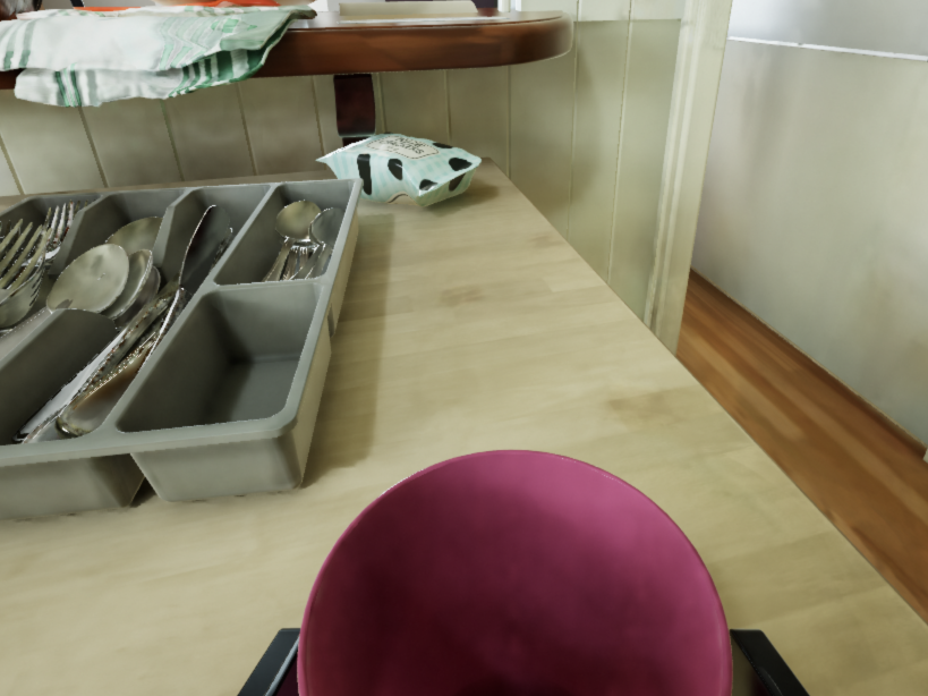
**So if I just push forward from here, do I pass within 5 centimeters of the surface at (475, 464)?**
Yes

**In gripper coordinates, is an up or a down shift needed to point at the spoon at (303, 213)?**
Go up.

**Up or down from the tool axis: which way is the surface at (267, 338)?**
For pointing at the surface at (267, 338), the required vertical shift in the tool frame is up.

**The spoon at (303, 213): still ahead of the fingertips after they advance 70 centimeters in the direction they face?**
No

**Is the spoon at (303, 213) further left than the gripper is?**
Yes

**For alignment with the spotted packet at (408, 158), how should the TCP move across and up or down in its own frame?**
Shift 8.7 centimeters to the left and 18.4 centimeters up.

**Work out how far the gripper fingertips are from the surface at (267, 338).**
Approximately 23.2 centimeters.

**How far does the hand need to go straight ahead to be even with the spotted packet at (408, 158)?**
Around 38.0 centimeters forward.

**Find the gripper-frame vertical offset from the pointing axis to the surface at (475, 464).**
The gripper's vertical error to the surface at (475, 464), expressed in its own frame, is 3.6 centimeters up.

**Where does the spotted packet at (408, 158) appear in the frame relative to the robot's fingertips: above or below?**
The spotted packet at (408, 158) appears above the robot's fingertips in the frame.

